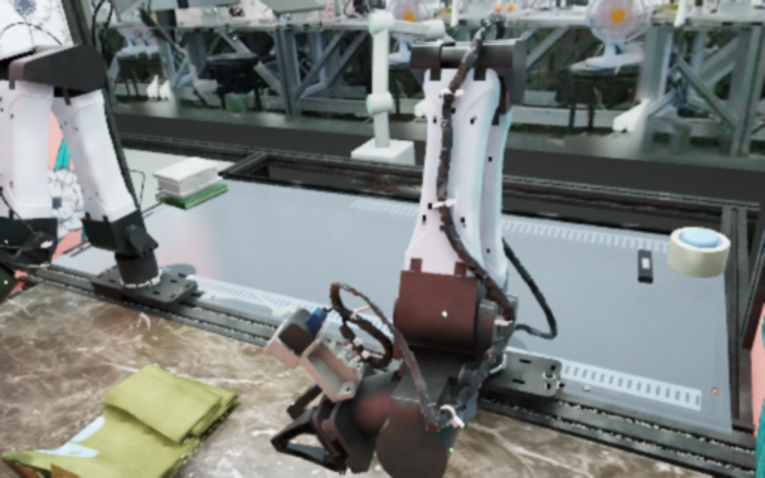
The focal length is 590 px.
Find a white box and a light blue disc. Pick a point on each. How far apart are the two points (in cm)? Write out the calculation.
White box: at (214, 178), depth ≈ 141.4 cm
Light blue disc: at (707, 241), depth ≈ 93.5 cm
Offset in the image plane ≈ 92.6 cm
Depth offset = 141.4 - 93.5 = 47.9 cm
Total distance = sqrt(offset in the image plane^2 + depth offset^2) = sqrt(92.6^2 + 47.9^2) = 104.3 cm
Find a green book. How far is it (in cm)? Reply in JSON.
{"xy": [221, 190], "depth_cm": 142.0}
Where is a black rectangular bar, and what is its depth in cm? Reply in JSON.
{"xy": [644, 269], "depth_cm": 95.6}
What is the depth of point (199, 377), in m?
0.826
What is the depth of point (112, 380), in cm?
83.4
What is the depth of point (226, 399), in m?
0.749
